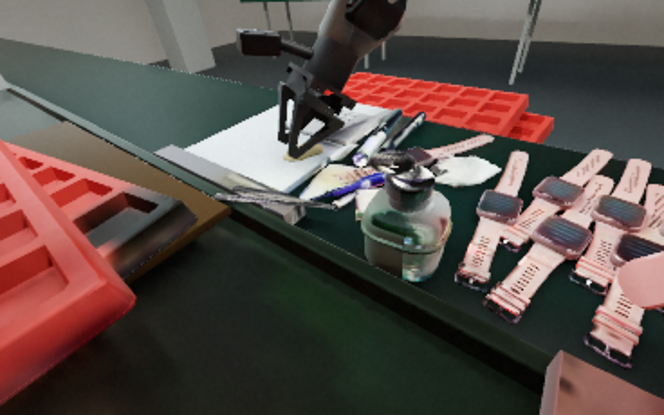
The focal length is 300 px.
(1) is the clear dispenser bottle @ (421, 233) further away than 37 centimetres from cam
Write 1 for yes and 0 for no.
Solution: 0
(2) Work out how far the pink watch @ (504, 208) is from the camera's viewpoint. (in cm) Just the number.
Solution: 29.6
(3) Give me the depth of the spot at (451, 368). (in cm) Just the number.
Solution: 20.2
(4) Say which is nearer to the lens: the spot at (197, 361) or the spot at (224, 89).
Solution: spot at (197, 361)
